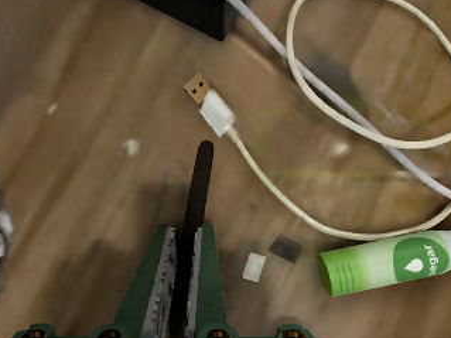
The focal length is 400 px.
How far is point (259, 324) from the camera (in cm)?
18.4
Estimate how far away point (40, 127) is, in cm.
19.9
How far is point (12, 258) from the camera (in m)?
0.189
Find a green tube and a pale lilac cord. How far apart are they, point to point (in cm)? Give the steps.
Green tube: at (373, 266), depth: about 16.8 cm
Pale lilac cord: at (399, 157), depth: about 17.9 cm
Offset in the image plane: about 4.9 cm
Depth offset = 17.9 - 16.8 = 1.1 cm
Straight-line distance = sqrt(offset in the image plane^2 + depth offset^2) = sqrt(4.9^2 + 1.1^2) = 5.0 cm
